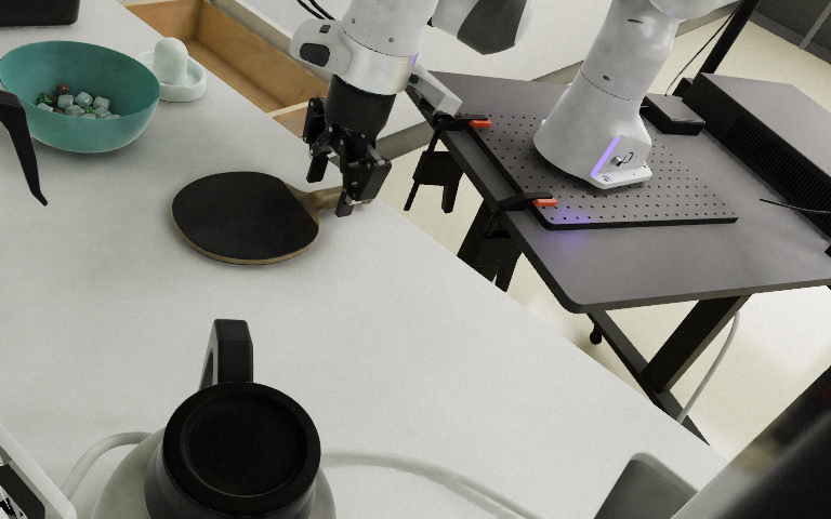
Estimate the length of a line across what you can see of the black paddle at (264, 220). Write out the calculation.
Real span ≈ 16.5 cm
Edges: (171, 206), (318, 229)
Apparent span = √((318 - 171)² + (229 - 206)²) = 149 px
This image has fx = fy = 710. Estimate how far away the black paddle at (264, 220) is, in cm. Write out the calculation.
Depth = focal length × real span / apparent span = 710 × 16.5 / 149 = 78.6 cm
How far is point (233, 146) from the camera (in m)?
0.930
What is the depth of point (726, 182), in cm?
141.6
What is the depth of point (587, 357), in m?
0.846
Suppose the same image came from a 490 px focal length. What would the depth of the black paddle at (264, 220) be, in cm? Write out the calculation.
Depth = focal length × real span / apparent span = 490 × 16.5 / 149 = 54.3 cm
